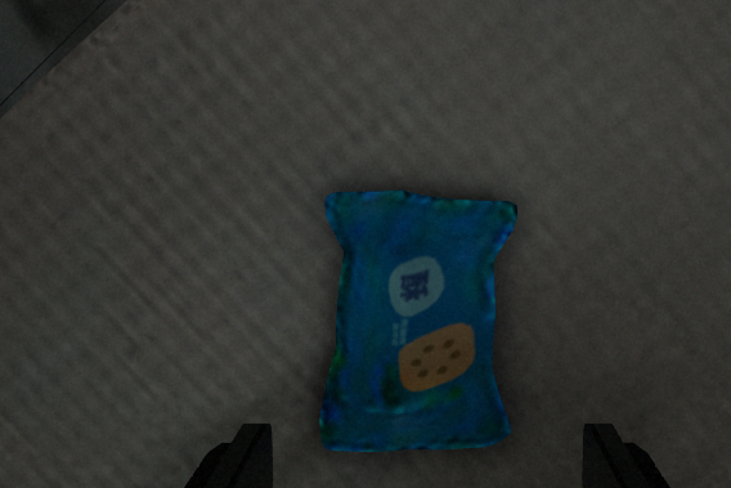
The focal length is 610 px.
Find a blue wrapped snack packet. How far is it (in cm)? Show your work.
Location: (436, 377)
Endpoints: (415, 449), (421, 194)
Apparent size = √((421 - 415)² + (449 - 194)²) = 255 px
Real size ≈ 10.2 cm
Distance from the camera = focal length · real size / apparent size = 610 · 10.2 / 255 = 24.4 cm
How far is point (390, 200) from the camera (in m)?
0.232
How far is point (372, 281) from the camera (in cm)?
23.0
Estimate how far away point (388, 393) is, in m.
0.228
